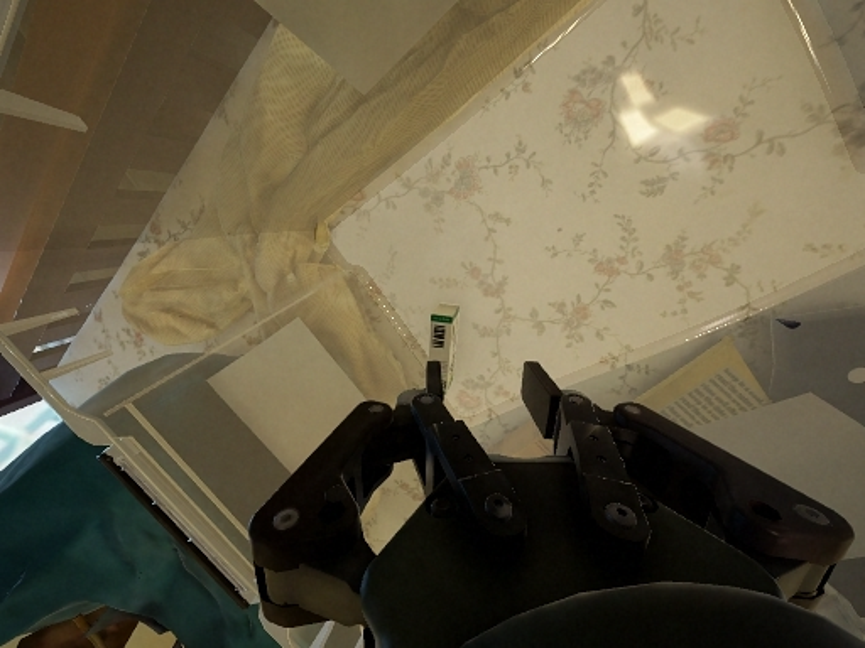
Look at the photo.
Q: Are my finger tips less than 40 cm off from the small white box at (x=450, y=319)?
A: Yes
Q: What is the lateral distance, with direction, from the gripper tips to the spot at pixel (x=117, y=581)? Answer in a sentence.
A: Seen from the wrist camera, the spot at pixel (x=117, y=581) is offset from the fingertips by 26.9 cm to the left.
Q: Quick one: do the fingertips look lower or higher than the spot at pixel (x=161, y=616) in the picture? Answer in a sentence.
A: In the picture, the fingertips appear higher than the spot at pixel (x=161, y=616).
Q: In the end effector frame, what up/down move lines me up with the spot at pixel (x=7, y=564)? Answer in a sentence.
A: Looking through the wrist camera, the vertical separation between the gripper's forward line and the spot at pixel (x=7, y=564) is 15.6 cm down.
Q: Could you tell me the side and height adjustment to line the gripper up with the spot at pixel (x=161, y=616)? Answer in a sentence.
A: The horizontal and vertical correction to target the spot at pixel (x=161, y=616) is 23.9 cm to the left and 21.9 cm down.
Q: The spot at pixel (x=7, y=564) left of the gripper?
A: Yes
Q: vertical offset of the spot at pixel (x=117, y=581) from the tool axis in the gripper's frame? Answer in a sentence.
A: Seen from the wrist camera, the spot at pixel (x=117, y=581) sits off the gripper axis vertically, at 18.7 cm down.
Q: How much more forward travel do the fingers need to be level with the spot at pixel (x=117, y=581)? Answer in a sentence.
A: Depth-wise, along the approach, the spot at pixel (x=117, y=581) lies in front of the fingers by 3.3 cm.
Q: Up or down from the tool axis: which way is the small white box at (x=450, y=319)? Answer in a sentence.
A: To aim directly at the small white box at (x=450, y=319), the end effector must shift, in its own frame, down.
